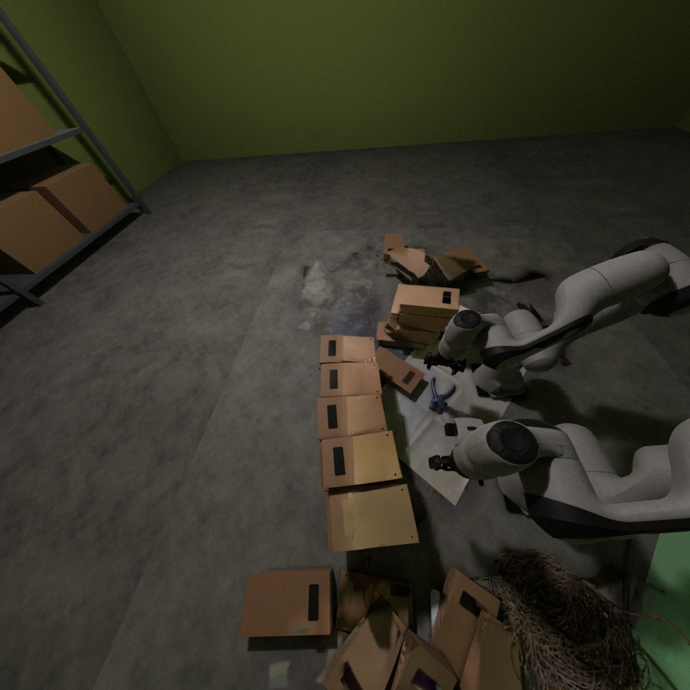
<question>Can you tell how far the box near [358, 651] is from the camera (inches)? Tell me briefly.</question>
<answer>Estimated at 24.5 in.</answer>
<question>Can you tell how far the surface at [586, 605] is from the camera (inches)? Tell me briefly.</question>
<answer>Estimated at 24.7 in.</answer>
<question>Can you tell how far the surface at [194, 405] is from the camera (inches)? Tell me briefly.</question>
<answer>Estimated at 46.0 in.</answer>
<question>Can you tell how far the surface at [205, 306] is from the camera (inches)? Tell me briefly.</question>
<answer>Estimated at 62.8 in.</answer>
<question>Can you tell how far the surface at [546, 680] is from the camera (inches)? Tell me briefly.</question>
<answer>Estimated at 22.9 in.</answer>
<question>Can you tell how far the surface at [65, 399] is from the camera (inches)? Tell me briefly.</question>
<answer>Estimated at 49.1 in.</answer>
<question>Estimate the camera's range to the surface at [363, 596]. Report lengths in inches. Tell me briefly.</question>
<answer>Somewhere near 28.2 in.</answer>
